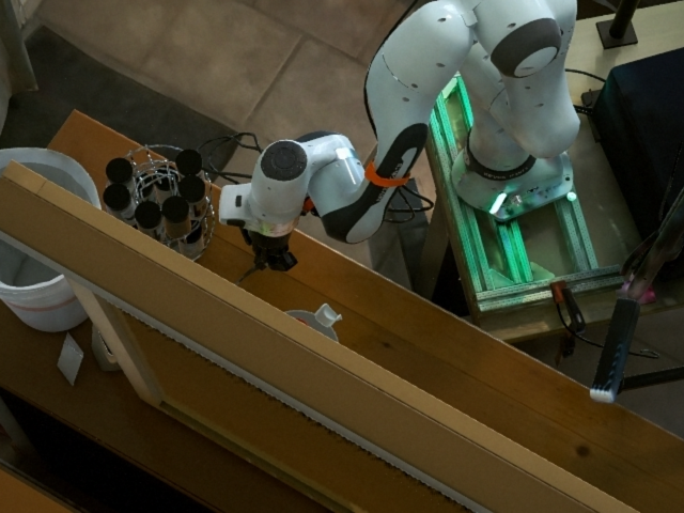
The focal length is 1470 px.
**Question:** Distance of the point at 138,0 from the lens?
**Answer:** 380 centimeters

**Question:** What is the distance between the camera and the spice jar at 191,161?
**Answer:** 241 centimeters

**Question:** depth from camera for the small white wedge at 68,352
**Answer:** 243 centimeters

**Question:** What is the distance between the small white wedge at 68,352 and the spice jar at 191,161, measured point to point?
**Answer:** 38 centimeters

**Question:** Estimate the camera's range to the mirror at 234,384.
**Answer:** 191 centimeters

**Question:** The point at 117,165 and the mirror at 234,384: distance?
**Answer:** 62 centimeters

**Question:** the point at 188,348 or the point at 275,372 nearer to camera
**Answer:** the point at 275,372

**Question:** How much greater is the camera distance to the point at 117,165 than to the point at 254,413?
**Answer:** 36 centimeters

